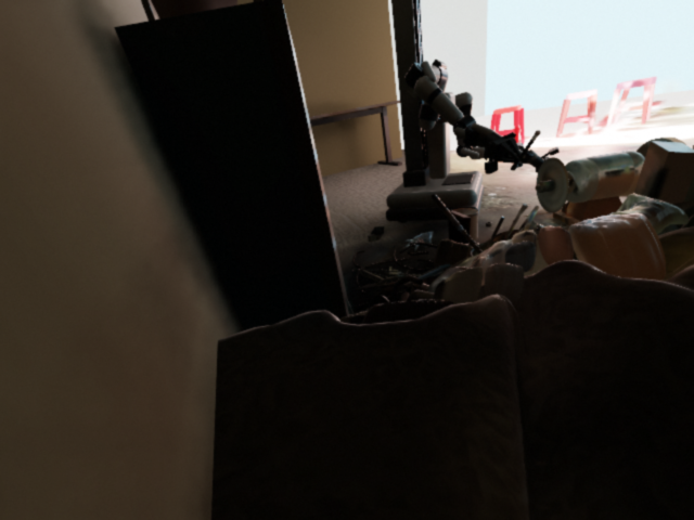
The distance between the lens and the spot at pixel column 40, row 138 is 0.183 m.
The spot at pixel column 164, row 446 and the spot at pixel column 77, row 43 are 0.400 m apart.
In this image, the depth of the spot at pixel column 10, row 372 is roughly 0.113 m.
The camera depth at the spot at pixel column 62, row 412 is 0.131 m.
The estimated depth of the spot at pixel column 55, row 42 from the camera is 0.249 m.
Relative to the spot at pixel column 164, row 446, the spot at pixel column 77, row 43 is further back by 0.094 m.
The distance between the lens and the spot at pixel column 188, row 485 is 0.217 m.
